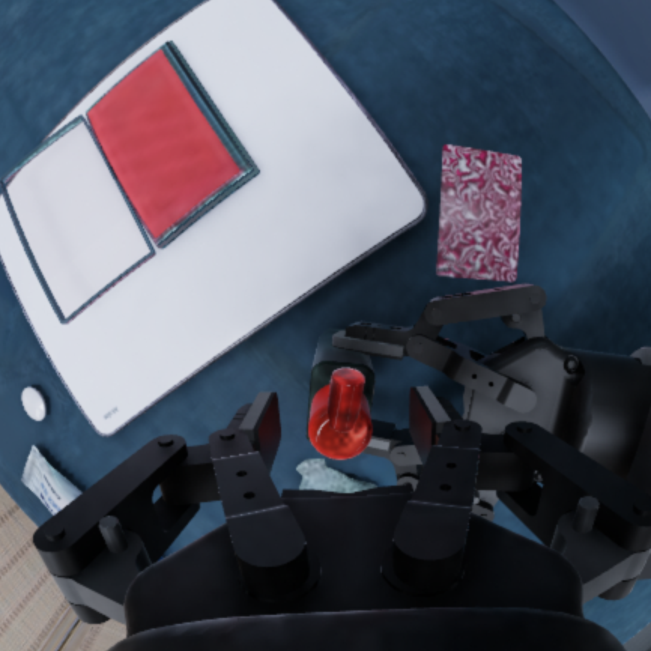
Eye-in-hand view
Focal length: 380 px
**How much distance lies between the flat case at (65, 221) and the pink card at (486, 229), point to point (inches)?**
From the flat case at (65, 221) to the pink card at (486, 229) it is 11 inches.

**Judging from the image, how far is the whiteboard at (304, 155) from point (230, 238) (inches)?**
The real-world distance between the whiteboard at (304, 155) and point (230, 238) is approximately 3 inches.

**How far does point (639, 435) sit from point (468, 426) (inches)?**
Straight-line distance, point (468, 426) to point (639, 435): 4 inches.

